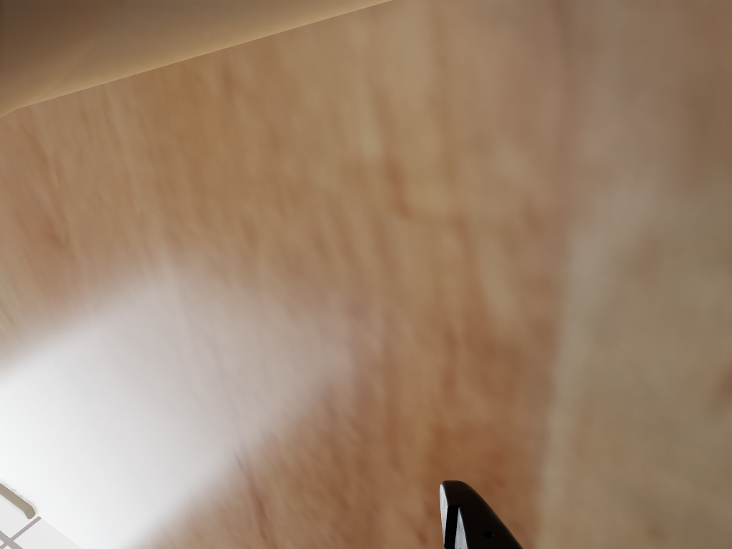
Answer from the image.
What's the front-to-back distance from pixel (86, 78) to pixel (471, 495), relative to the camera? 7.3cm
Is it pixel (478, 536) or pixel (75, 82) that's closer to the camera? Pixel (75, 82)
what's the real distance pixel (239, 36) to pixel (86, 78) 1.3cm
Estimate how far from the lens pixel (312, 18) is. 5.1cm
What depth does the camera see pixel (239, 36) at? 4.3cm
How far into the scene is pixel (112, 53), counting from the camera? 3.1cm
